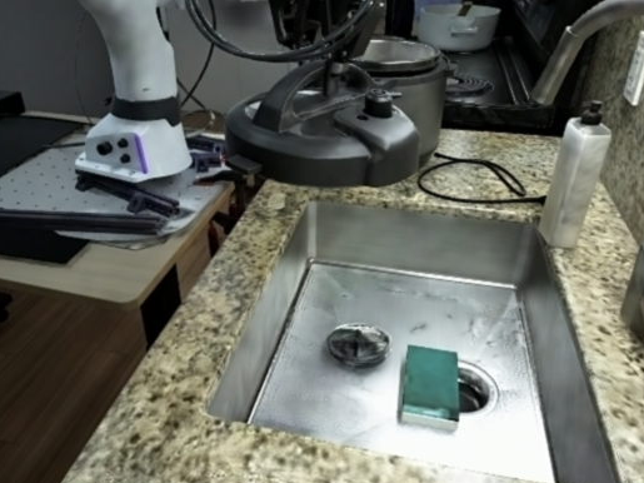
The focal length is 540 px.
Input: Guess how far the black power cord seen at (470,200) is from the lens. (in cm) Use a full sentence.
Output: The z-distance from the camera to the black power cord seen at (470,200) is 92.9 centimetres.
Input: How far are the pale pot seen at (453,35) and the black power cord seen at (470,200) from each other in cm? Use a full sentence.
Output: The estimated distance from the black power cord seen at (470,200) to the pale pot seen at (453,35) is 89.3 centimetres.
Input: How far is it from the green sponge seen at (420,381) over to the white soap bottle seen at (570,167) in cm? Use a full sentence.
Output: Between the green sponge seen at (420,381) and the white soap bottle seen at (570,167), the distance is 35.8 centimetres.
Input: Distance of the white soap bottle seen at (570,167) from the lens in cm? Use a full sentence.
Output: Relative to the camera, the white soap bottle seen at (570,167) sits at a depth of 75.4 centimetres.
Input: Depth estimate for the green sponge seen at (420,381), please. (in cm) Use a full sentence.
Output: From the look of it, the green sponge seen at (420,381) is 74.6 centimetres from the camera.
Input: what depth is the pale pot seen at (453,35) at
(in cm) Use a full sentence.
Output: The distance between the lens and the pale pot seen at (453,35) is 162.3 centimetres.
